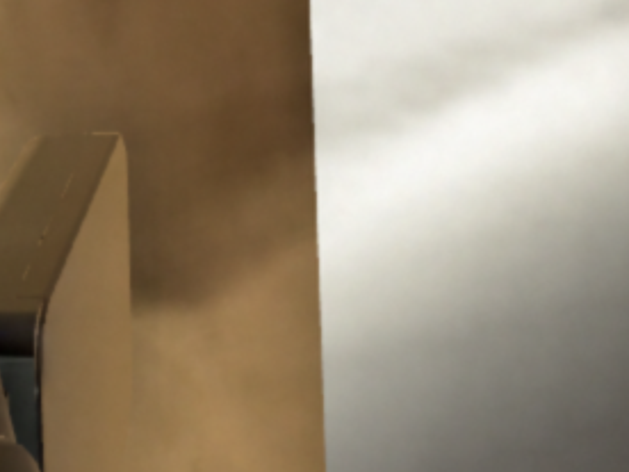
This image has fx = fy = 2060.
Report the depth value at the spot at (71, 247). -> It's roughly 116 mm from the lens.
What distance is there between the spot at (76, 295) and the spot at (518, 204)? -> Best guess: 43 mm.
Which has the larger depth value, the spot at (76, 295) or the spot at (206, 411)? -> The spot at (206, 411) is further away.
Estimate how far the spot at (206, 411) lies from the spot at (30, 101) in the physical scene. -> Best guess: 27 mm.
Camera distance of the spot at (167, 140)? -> The depth is 150 mm.
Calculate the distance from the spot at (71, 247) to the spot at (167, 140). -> roughly 35 mm
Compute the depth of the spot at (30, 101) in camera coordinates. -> 149 mm.
